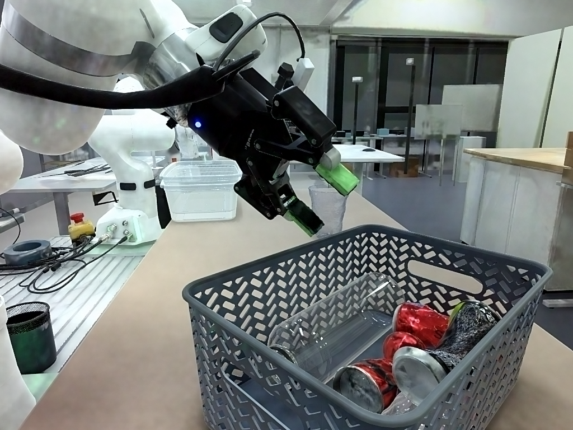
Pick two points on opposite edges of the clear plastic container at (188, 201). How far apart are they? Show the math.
True size: about 17.7 cm
Edges: (167, 200), (236, 203)
Apparent size = sqrt((236 - 167)^2 + (203 - 200)^2) = 69 px
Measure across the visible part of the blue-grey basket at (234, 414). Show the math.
True size: about 30.5 cm
Edges: (191, 326), (532, 326)
Apparent size = 532 - 191 = 341 px
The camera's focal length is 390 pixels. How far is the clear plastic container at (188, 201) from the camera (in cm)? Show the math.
Distance from the camera = focal length * true size / apparent size = 390 * 17.7 / 69 = 100.0 cm
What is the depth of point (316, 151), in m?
0.34
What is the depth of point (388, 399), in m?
0.34
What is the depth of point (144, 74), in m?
0.38
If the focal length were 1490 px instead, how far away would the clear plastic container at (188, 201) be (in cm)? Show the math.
Distance from the camera = focal length * true size / apparent size = 1490 * 17.7 / 69 = 382.2 cm
